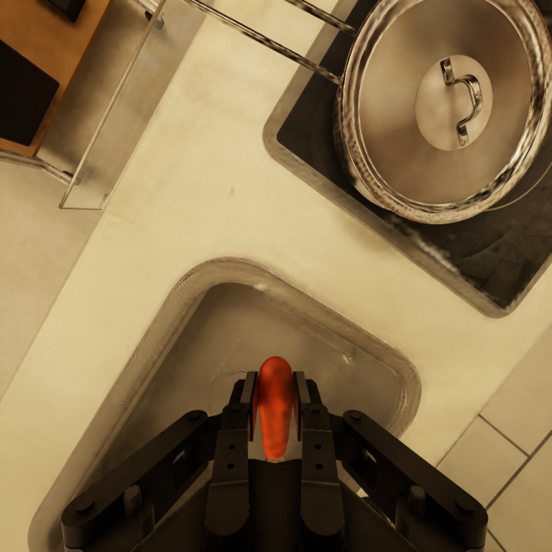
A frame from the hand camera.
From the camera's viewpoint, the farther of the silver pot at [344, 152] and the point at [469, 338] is the point at [469, 338].
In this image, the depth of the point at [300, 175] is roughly 0.14m.
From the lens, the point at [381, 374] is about 0.21m away.
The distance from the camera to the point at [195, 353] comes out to 0.23m.
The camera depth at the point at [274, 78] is 0.13m.
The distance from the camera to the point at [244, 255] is 0.15m.
